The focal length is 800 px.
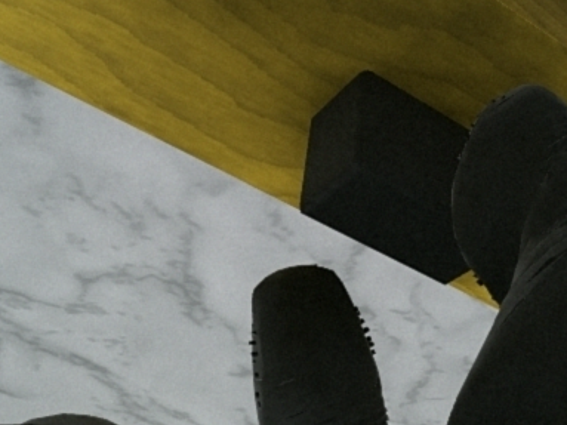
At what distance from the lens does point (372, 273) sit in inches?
9.42

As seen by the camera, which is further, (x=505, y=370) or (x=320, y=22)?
(x=320, y=22)

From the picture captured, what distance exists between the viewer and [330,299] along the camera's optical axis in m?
0.130

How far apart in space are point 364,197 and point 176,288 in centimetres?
15.5

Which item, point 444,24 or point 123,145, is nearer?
point 444,24

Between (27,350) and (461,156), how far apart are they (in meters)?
0.252

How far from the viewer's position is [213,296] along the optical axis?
261 millimetres

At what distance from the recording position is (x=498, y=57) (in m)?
0.116

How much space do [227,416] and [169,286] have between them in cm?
9.7

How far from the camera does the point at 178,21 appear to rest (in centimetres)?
11.8

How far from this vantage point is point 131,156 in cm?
21.0

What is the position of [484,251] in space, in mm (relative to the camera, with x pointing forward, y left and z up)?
(85, -21, -4)

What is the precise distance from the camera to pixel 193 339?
0.286m

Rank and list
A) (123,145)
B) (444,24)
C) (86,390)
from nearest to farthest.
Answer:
(444,24)
(123,145)
(86,390)

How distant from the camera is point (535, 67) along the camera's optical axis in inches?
4.60

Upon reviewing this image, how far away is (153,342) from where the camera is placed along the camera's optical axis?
0.955 feet

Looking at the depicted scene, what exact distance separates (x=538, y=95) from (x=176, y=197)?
0.146 m

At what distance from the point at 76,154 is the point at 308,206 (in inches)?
4.38

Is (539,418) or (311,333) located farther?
(311,333)

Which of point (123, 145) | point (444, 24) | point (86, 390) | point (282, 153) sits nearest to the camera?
point (444, 24)

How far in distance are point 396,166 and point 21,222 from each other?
159mm

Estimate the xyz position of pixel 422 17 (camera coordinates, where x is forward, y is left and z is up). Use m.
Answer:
(0.112, -0.020, 0.028)

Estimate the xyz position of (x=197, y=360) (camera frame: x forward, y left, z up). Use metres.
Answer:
(0.298, 0.031, -0.054)
